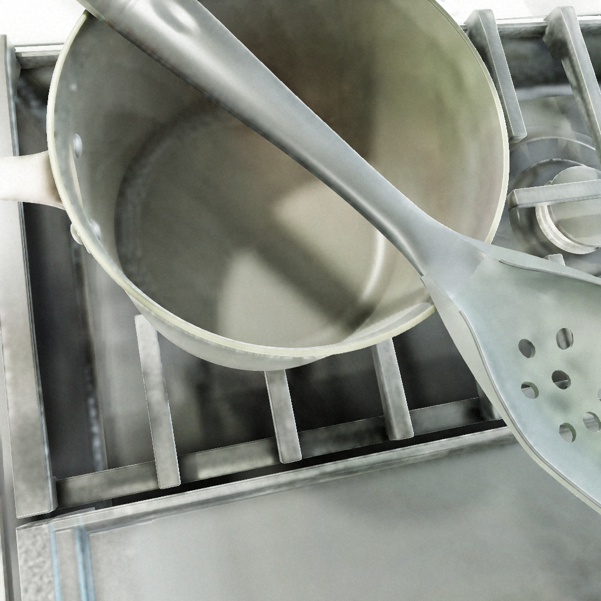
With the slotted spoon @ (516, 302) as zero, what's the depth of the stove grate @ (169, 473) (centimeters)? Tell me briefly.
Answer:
It's 7.7 centimeters farther away.
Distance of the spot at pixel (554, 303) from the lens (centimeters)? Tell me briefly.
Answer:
Estimated at 21.0 centimeters.
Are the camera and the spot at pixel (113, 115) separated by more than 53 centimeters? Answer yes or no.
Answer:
No
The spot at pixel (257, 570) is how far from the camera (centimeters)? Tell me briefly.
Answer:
29.2 centimeters, roughly.
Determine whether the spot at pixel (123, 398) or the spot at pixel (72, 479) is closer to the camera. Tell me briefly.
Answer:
The closer one is the spot at pixel (72, 479).
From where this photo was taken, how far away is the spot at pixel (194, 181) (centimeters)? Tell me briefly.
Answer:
Somewhere near 32.3 centimeters.
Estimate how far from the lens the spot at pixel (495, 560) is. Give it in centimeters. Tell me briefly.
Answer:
The camera is 31.2 centimeters from the spot at pixel (495, 560).
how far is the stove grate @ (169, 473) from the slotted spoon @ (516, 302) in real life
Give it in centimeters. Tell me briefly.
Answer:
That's roughly 17.7 centimeters.
